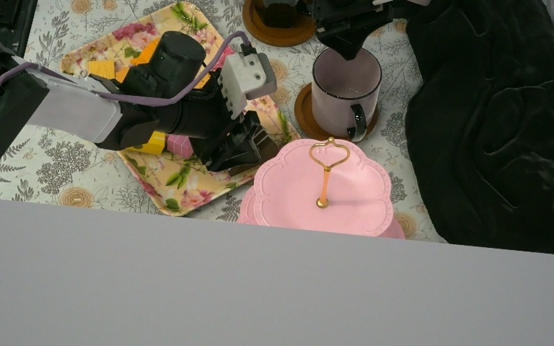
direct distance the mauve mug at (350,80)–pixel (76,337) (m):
1.11
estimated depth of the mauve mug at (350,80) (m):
1.91
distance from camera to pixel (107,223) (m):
0.73
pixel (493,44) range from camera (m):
1.92
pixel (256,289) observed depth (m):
0.77
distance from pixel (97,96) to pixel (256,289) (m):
0.82
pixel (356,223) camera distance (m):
1.58
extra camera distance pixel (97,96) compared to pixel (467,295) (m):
0.80
